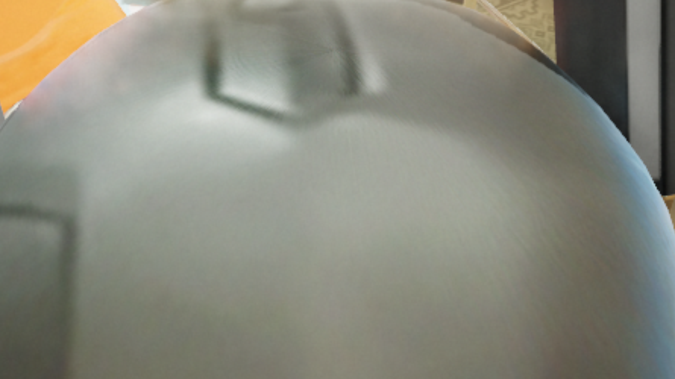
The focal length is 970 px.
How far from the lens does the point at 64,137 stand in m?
0.08

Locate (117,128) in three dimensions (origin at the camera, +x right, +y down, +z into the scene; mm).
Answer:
(-17, -5, 74)

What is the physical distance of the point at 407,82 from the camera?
0.08 m

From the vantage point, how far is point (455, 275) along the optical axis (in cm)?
6.0

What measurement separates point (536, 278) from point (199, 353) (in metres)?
0.02

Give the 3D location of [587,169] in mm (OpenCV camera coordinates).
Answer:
(19, -2, 74)

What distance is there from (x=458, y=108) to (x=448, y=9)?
0.03 m

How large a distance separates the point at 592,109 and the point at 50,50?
0.903 feet

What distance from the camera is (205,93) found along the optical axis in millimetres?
77

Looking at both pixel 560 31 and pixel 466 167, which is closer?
pixel 466 167

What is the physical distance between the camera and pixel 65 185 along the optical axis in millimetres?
70

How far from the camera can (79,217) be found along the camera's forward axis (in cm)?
6.6

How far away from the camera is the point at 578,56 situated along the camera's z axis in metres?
0.10

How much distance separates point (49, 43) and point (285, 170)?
287 millimetres

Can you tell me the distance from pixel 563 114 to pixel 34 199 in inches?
1.67

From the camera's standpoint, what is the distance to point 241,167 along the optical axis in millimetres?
67

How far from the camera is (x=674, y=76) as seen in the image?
0.09 metres

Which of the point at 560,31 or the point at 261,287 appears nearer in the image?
the point at 261,287

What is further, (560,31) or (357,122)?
(560,31)

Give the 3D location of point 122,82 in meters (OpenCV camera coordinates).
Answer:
(-0.018, -0.009, 0.082)
